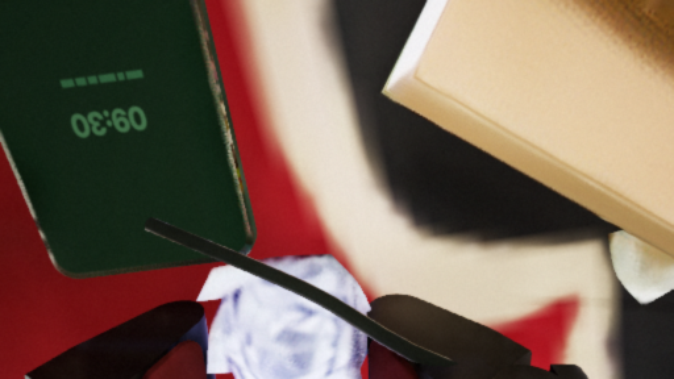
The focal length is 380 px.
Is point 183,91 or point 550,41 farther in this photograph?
point 183,91

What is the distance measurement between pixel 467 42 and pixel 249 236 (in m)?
0.10

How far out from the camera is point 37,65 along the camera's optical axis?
12.4 centimetres

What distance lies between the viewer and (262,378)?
138 millimetres

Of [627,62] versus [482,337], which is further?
[482,337]

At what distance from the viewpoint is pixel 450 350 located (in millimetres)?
124

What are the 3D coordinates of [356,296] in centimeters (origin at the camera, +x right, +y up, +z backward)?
(0.7, -4.0, -14.3)

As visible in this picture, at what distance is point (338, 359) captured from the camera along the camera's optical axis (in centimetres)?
14.5

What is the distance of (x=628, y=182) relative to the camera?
0.09 m

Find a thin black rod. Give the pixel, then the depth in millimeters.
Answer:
[302,286], 129 millimeters

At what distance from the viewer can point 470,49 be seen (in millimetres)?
85

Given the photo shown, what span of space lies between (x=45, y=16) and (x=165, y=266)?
0.09m

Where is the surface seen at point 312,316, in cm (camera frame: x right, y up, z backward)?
(-0.8, -4.3, -13.1)

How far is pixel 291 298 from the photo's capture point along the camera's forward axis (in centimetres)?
12.9

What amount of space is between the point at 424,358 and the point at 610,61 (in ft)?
0.31

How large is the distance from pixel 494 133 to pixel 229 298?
10.6 centimetres

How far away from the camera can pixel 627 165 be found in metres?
0.09
